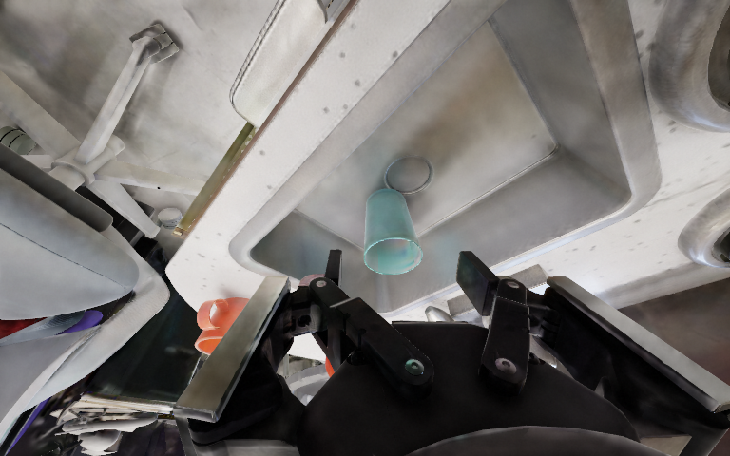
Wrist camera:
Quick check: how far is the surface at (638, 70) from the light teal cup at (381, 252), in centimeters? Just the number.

18.5

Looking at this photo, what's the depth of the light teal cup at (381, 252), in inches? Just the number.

9.3

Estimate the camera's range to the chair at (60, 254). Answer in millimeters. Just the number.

361

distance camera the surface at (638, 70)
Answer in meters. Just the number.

0.110

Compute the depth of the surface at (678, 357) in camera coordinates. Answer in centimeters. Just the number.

7.4

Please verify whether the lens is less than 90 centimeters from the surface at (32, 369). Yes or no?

Yes.

